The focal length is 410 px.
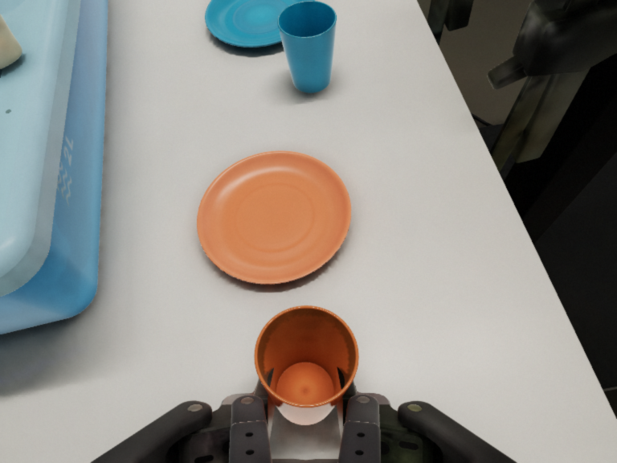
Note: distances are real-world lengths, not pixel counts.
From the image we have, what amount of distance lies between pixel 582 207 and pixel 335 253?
0.716 metres

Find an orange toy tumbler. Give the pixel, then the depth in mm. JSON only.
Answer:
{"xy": [310, 379], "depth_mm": 206}

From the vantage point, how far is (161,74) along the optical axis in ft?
1.144

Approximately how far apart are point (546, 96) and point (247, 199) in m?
0.227

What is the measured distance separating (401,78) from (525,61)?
88 mm

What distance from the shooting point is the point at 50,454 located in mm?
213

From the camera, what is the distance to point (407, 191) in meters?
0.274

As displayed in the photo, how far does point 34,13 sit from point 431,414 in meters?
0.282

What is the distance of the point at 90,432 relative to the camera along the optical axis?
0.216m

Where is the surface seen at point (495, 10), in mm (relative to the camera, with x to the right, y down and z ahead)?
(616, -727, 1367)

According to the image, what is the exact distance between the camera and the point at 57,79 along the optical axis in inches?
8.31

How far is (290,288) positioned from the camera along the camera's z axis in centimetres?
24.7

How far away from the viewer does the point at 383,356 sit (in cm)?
22.4

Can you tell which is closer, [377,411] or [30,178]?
[377,411]

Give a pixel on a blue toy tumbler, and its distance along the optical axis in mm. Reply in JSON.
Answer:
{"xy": [311, 45], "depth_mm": 281}

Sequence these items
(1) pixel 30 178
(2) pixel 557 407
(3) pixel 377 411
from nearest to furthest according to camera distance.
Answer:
1. (3) pixel 377 411
2. (1) pixel 30 178
3. (2) pixel 557 407

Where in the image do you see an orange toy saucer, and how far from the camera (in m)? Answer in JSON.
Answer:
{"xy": [296, 199], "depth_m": 0.272}

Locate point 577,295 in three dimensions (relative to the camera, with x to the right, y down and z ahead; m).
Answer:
(0.450, 0.107, 0.695)

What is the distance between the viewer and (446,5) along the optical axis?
1.421ft

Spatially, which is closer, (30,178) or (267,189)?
(30,178)
